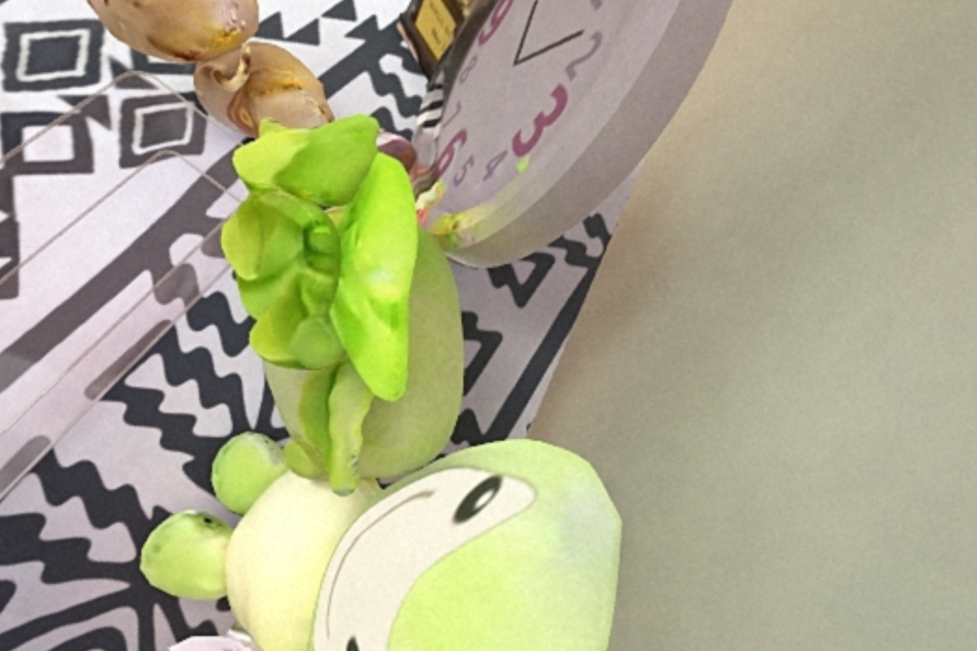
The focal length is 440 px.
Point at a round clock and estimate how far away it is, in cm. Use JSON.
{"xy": [564, 114], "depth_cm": 22.7}
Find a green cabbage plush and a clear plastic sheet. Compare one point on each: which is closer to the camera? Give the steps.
Green cabbage plush: pixel (386, 389), depth ≈ 17.2 cm
Clear plastic sheet: pixel (138, 183), depth ≈ 30.7 cm
Compare the depths: 17.2 < 30.7
Closer to the camera: green cabbage plush
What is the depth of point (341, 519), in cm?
22.7
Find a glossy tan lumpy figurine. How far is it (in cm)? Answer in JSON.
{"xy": [203, 25], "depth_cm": 24.9}
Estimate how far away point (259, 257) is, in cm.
18.6
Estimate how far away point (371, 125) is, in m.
0.181
